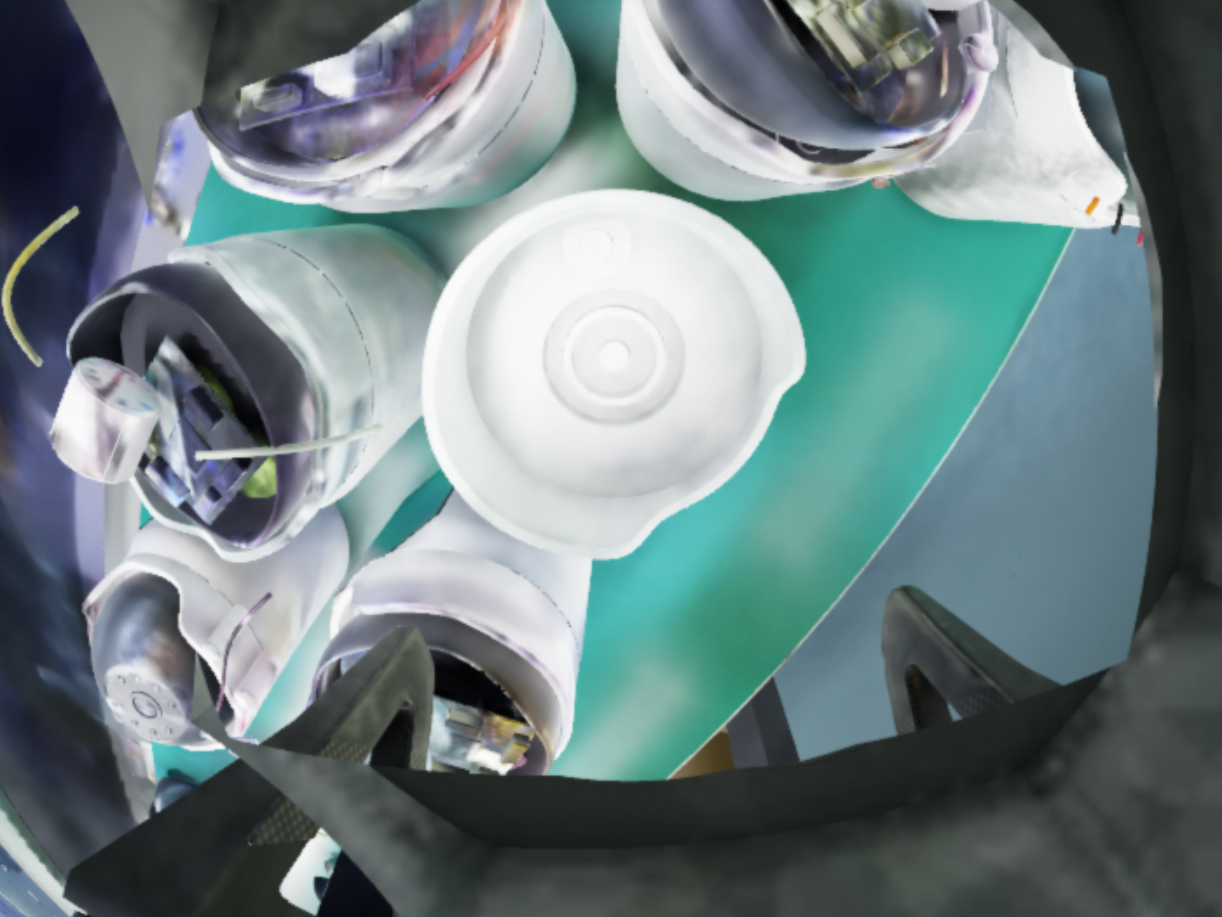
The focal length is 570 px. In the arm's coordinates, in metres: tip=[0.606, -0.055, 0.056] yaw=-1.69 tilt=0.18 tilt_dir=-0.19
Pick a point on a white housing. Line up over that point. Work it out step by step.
White housing: pixel (599, 369)
Where the gripper would land: (645, 527)
Offset right in the image ≈ -0.008 m
Offset up in the image ≈ 0.034 m
Image right, in the arm's axes = (cos(yaw), sin(yaw)) = (cos(-1.69), sin(-1.69)) = (-0.119, -0.993)
Image up, in the arm's axes = (-sin(yaw), cos(yaw)) = (0.993, -0.119)
Move = offset right × image right + offset up × image up = -0.008 × (-0.119, -0.993) + 0.034 × (0.993, -0.119) = (0.035, 0.004) m
New position = tip + move = (0.606, -0.055) + (0.035, 0.004) = (0.641, -0.051) m
Length of the move = √(0.035² + 0.004²) = 0.035 m
Lined up already (within 0.02 m)? 0.035 ≥ 0.02, so no
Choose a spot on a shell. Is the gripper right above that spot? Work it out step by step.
Shell: pixel (177, 334)
Where the gripper would land: (645, 527)
Offset right in the image ≈ -0.106 m
Offset up in the image ≈ 0.065 m
Image right, in the arm's axes = (cos(yaw), sin(yaw)) = (cos(-1.69), sin(-1.69)) = (-0.119, -0.993)
Image up, in the arm's axes = (-sin(yaw), cos(yaw)) = (0.993, -0.119)
Move = offset right × image right + offset up × image up = -0.106 × (-0.119, -0.993) + 0.065 × (0.993, -0.119) = (0.077, 0.098) m
New position = tip + move = (0.606, -0.055) + (0.077, 0.098) = (0.683, 0.043) m
Length of the move = √(0.077² + 0.098²) = 0.125 m
Lined up (within 0.02 m)? 0.125 ≥ 0.02, so no
